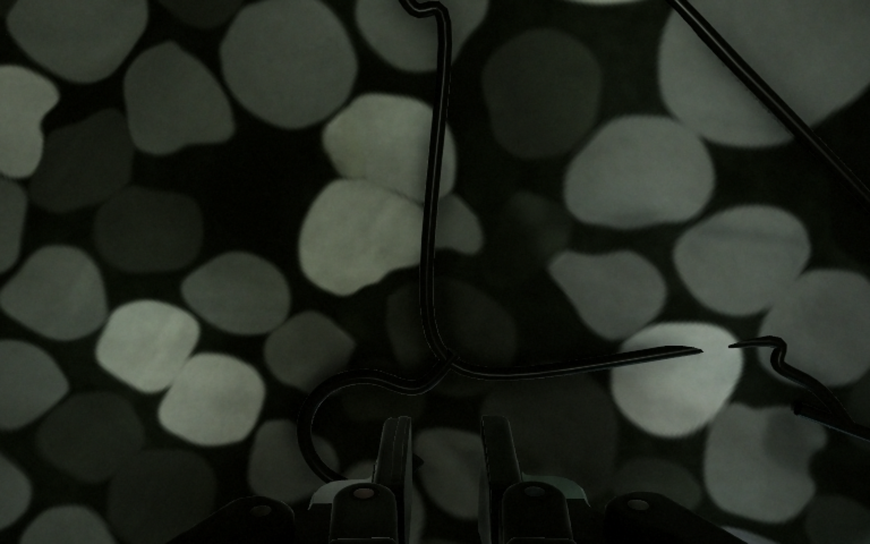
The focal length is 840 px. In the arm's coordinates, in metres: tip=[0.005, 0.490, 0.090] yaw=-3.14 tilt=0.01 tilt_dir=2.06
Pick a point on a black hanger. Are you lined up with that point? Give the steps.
Black hanger: at (444, 58)
Spot straight below the gripper: (441, 302)
Gap right in the picture ≈ 0.000 m
Gap up in the picture ≈ 0.096 m
Picture right, in the arm's axes = (cos(yaw), sin(yaw)) = (cos(-3.14), sin(-3.14)) = (-1.000, -0.002)
Picture up, in the arm's axes = (-sin(yaw), cos(yaw)) = (0.002, -1.000)
Move = gap right · picture right + gap up · picture up = 0.000 · (-1.000, -0.002) + 0.096 · (0.002, -1.000) = (0.000, -0.096) m
Target = tip + move = (0.005, 0.490) + (0.000, -0.096) = (0.005, 0.394) m
Length of the move = √(0.000² + (-0.096)²) = 0.096 m
Lined up (within 0.02 m)? 0.096 ≥ 0.02, so no
